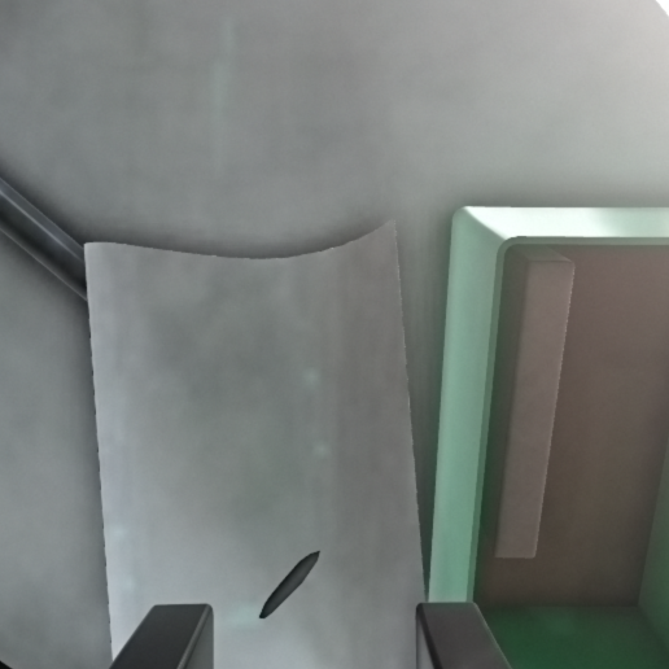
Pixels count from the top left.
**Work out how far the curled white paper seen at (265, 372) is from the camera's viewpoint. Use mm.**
215

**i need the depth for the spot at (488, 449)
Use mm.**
194

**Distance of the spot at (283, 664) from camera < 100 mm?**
nope

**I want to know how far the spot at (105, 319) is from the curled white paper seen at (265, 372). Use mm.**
47

